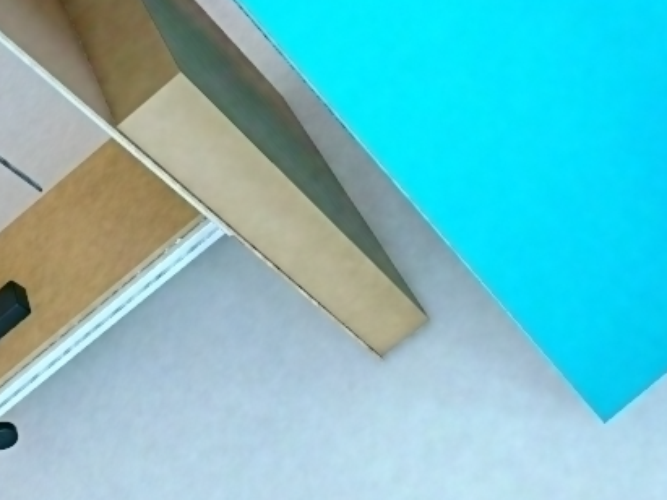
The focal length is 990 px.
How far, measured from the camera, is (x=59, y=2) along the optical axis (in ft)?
3.989

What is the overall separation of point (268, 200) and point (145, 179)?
62.7 cm

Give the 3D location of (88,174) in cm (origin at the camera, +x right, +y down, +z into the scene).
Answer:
(-45.5, -14.0, 184.4)

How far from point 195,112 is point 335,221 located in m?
0.276

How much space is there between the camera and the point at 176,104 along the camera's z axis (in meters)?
1.043

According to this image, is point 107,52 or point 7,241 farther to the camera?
point 7,241

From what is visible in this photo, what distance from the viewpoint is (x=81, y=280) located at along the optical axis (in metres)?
1.696

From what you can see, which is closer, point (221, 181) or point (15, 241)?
point (221, 181)

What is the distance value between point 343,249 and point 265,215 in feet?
0.442

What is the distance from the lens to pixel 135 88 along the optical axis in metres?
1.050

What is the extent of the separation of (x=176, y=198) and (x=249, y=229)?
0.511 m

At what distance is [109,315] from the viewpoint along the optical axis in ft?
5.480

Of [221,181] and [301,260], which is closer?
[221,181]

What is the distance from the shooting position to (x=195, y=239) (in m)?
1.624

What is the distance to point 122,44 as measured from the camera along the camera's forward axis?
3.634ft

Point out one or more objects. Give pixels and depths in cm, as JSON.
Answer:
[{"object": "cardboard box", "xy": [283, 205], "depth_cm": 118.8}]

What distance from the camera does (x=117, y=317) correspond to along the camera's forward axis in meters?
1.666

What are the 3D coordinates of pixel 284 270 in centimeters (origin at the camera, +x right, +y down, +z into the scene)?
(-6.2, 2.6, 125.9)
